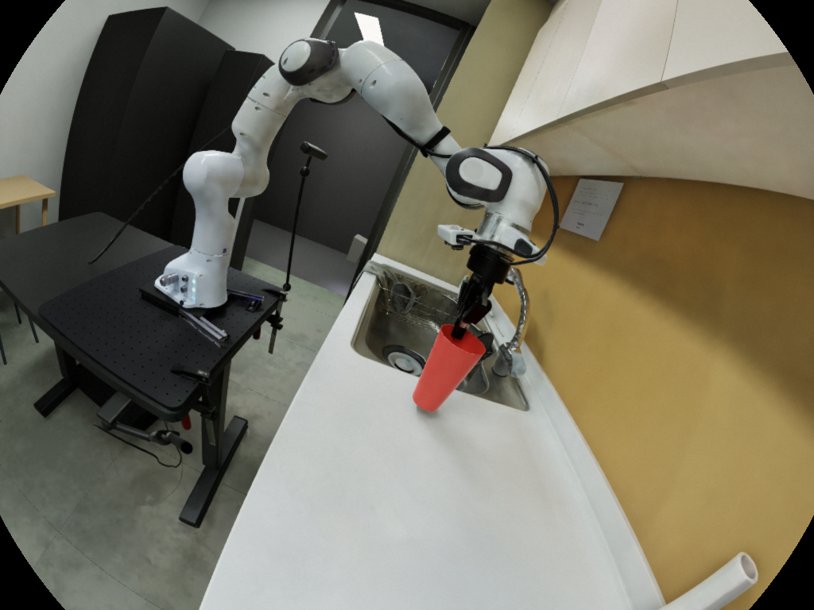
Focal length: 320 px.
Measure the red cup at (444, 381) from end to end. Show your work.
True span ≈ 16.5 cm
Endpoints: (432, 411), (466, 330)
Apparent span = √((466 − 432)² + (411 − 330)²) = 88 px
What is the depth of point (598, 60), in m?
0.452
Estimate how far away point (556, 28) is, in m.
0.822
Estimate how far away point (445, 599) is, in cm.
25.7
